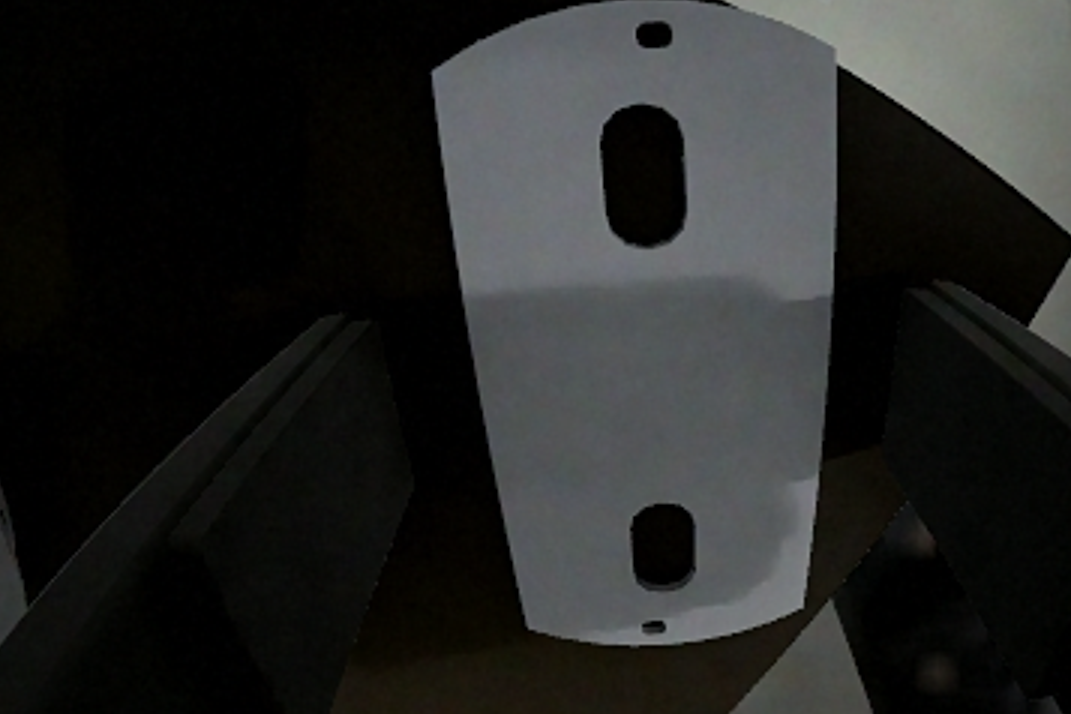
Verify: width of the light grey mounting plate near <730, 328> > 3 inches? Answer in JSON.
Answer: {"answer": false}
